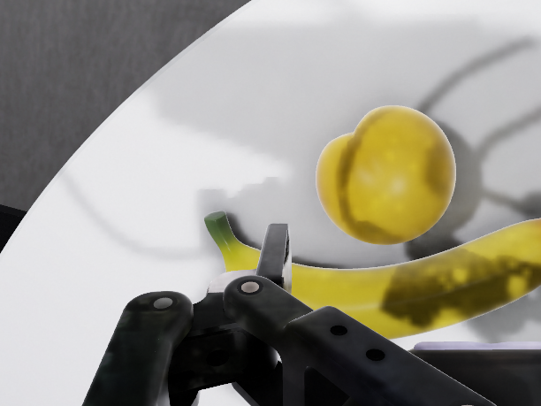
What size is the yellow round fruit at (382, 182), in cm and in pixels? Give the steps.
Physical size ~ 5.9 cm
Endpoints: (332, 221), (445, 135)
Size in the image = sqrt((445 - 332)**2 + (221 - 135)**2) = 142 px
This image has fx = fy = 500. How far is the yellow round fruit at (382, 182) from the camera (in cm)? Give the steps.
Depth = focal length * physical size / size in the image = 500 * 5.9 / 142 = 20.8 cm
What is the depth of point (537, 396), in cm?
8.3
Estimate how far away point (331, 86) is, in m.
0.235
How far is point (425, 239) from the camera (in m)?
0.261
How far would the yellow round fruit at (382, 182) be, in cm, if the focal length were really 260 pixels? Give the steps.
Depth = focal length * physical size / size in the image = 260 * 5.9 / 142 = 10.8 cm
